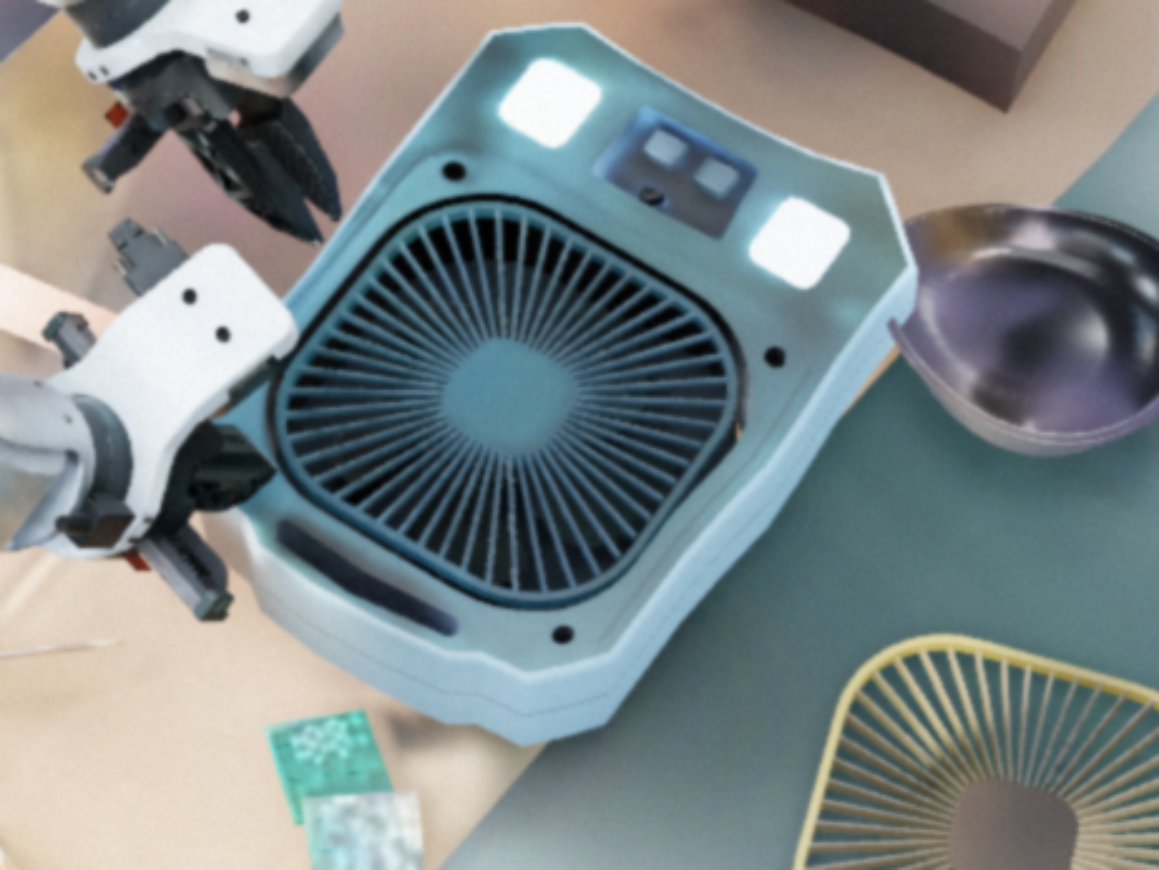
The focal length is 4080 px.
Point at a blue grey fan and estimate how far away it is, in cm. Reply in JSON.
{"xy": [519, 554], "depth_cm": 155.4}
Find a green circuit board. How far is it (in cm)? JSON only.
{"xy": [310, 763], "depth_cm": 153.0}
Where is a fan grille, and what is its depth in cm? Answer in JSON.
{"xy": [1027, 866], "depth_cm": 152.0}
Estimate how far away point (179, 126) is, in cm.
158.9
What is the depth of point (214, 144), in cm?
158.8
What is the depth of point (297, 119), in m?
1.615
